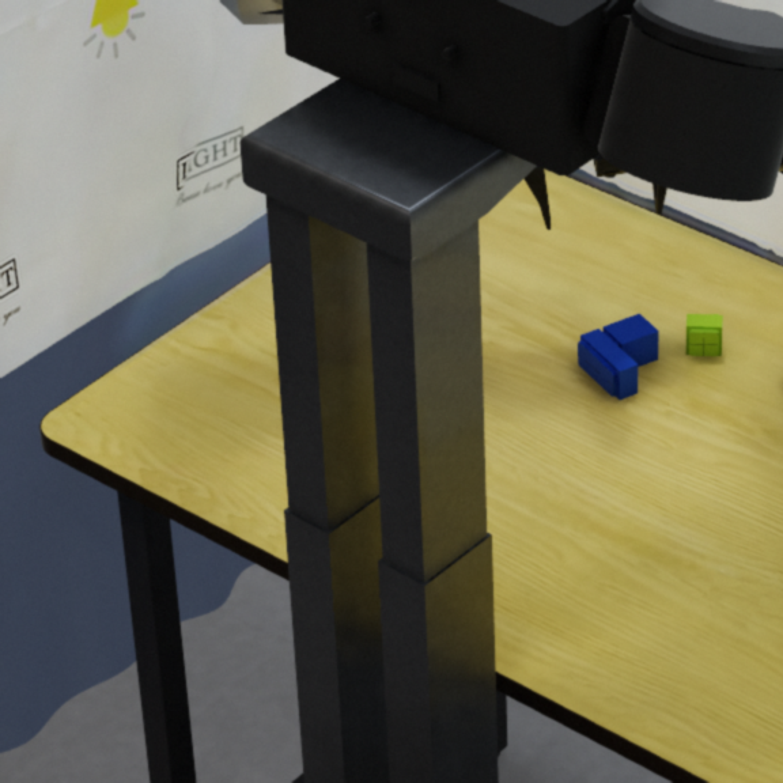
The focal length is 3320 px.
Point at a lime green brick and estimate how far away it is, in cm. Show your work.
Pixel: (710, 335)
Edges: (703, 355), (705, 314)
Size in pixels = sqrt((705 - 703)^2 + (355 - 314)^2) = 41 px
Real size: about 3.7 cm
Depth = focal length * real size / size in pixels = 3320 * 3.7 / 41 = 299.6 cm
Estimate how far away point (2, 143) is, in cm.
279.6
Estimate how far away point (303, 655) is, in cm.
255.0
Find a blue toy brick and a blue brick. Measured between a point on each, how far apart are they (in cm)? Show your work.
Blue toy brick: pixel (596, 358), depth: about 290.0 cm
Blue brick: pixel (639, 344), depth: about 292.3 cm
Gap in the image plane: about 4.1 cm
Depth gap = 292.3 - 290.0 = 2.3 cm
Distance = sqrt(gap in the image plane^2 + depth gap^2) = sqrt(4.1^2 + 2.3^2) = 4.7 cm
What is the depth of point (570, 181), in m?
3.179
